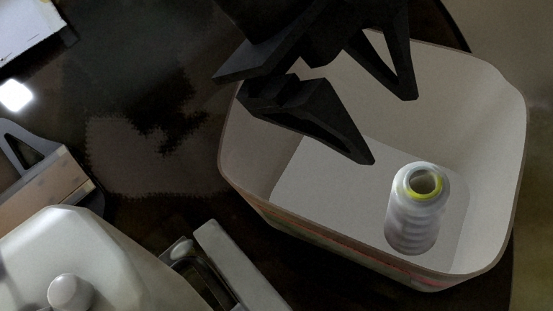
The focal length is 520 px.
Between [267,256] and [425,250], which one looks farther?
[267,256]

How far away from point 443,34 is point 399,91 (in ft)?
0.754

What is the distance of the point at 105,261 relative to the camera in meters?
0.185

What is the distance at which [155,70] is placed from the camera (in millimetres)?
580

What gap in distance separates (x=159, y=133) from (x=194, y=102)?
0.161 ft

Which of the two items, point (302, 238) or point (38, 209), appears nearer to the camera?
point (302, 238)

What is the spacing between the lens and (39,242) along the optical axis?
0.195 meters

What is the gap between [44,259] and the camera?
19.1cm

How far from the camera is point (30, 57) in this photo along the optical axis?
2.041 feet

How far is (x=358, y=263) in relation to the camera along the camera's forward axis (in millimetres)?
434

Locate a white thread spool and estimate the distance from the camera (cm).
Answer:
(411, 220), 36.1 cm

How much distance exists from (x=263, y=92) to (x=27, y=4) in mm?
492

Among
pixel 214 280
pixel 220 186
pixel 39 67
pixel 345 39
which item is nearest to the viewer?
pixel 345 39

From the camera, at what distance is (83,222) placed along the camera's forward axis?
19.5cm

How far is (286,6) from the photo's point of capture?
264 mm

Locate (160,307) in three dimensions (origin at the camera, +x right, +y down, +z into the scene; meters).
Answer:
(-0.043, 0.056, 0.190)

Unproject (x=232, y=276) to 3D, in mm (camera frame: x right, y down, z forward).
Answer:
(-33, 91, 387)

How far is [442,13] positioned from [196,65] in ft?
0.885
